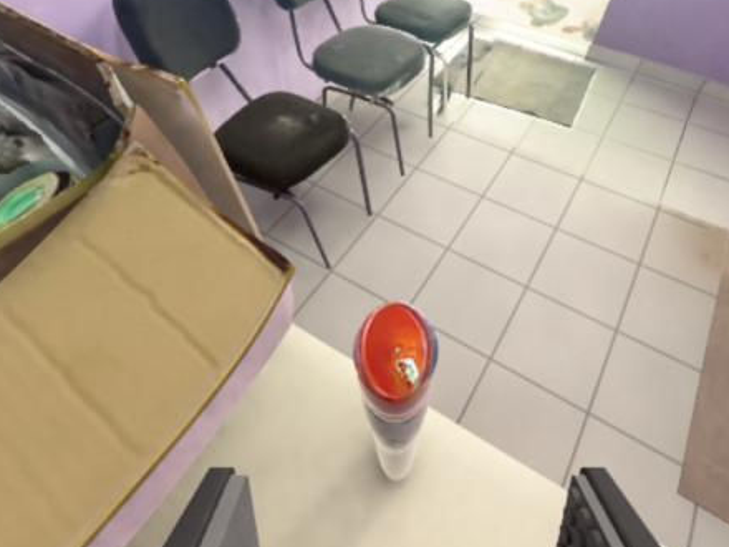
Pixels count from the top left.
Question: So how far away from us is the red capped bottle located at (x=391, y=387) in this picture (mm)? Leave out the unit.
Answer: 154

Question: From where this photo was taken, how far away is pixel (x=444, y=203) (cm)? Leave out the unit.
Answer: 176.3

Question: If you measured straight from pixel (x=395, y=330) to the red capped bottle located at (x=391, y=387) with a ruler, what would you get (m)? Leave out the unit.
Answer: 0.024

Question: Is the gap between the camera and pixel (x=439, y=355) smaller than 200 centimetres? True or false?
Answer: true

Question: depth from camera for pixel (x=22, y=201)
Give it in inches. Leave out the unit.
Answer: 8.0

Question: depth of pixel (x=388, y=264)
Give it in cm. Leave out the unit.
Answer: 160.9

